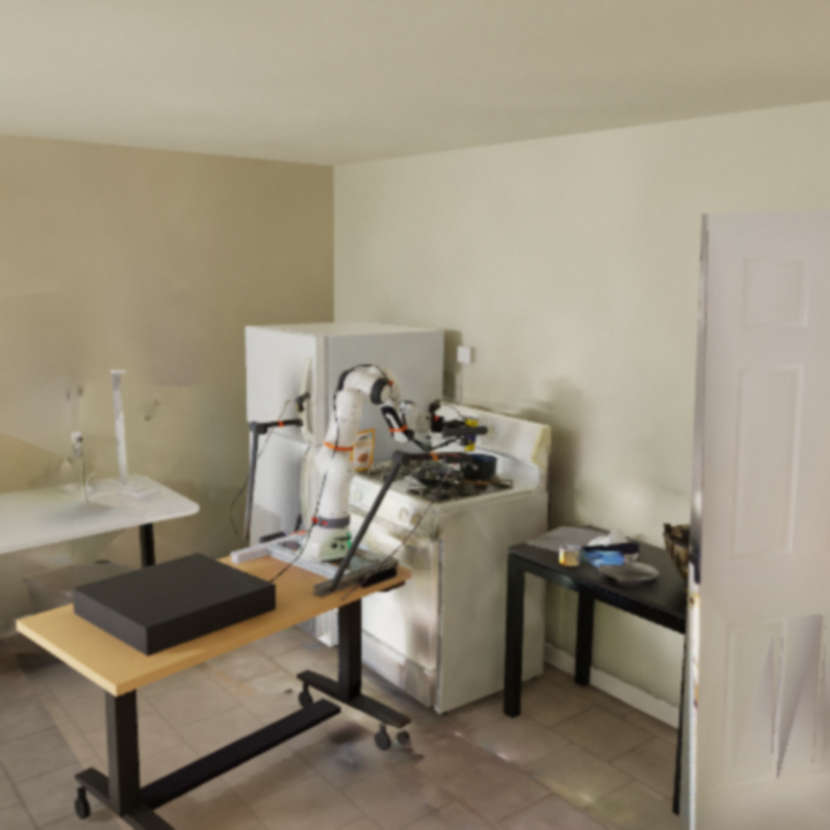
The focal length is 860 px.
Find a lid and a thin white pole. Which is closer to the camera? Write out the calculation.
Lid: at (623, 576), depth ≈ 313.2 cm
Thin white pole: at (115, 378), depth ≈ 413.9 cm
Compare the depths: 313.2 < 413.9
Closer to the camera: lid
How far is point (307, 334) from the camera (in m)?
3.95
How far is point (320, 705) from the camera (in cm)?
344.5
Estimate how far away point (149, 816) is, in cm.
272.5
